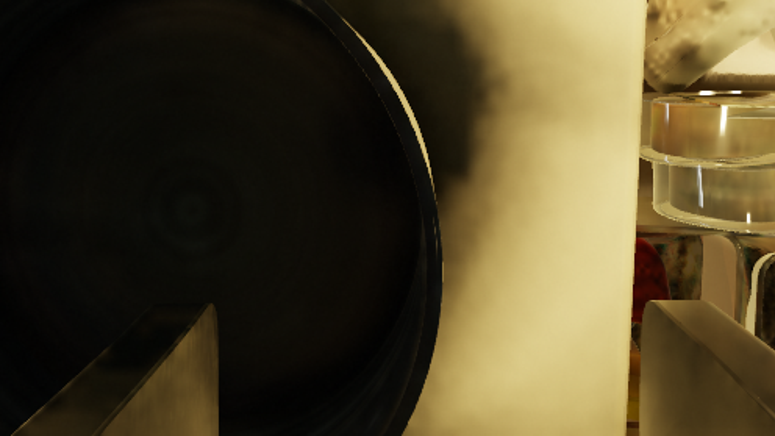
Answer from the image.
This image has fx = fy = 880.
> In the wrist camera image, what side-to-side and up-down translation aligns the tool tip with the point at (603, 116)?
Options: right 3.5 cm; up 2.3 cm | right 3.5 cm; down 2.3 cm | left 3.5 cm; up 2.3 cm | left 3.5 cm; down 2.3 cm
right 3.5 cm; up 2.3 cm
> How far must the jaws travel forward to reach the level of the point at (603, 116)?
Options: 5.0 cm | 13.9 cm | 3.0 cm | 8.4 cm
8.4 cm
> teleop check: sideways distance from claw to the point at (611, 139)?
Options: right 3.7 cm | left 3.7 cm
right 3.7 cm
> What left-right shift would put the TCP in line with the point at (292, 235)?
Options: right 2.7 cm | left 2.7 cm
left 2.7 cm
> Suppose you drive the end effector forward by 3.8 cm. Would you still come up short of the point at (611, 139)?
Options: No | Yes
Yes
> Where is the point at (611, 139) vertically relative to where my hand is pointing, in the wrist camera image? [cm]
Up 1.8 cm
> Going 20 cm along the direction the fingers point: short of the point at (292, 235) still?
Options: Yes | No
No
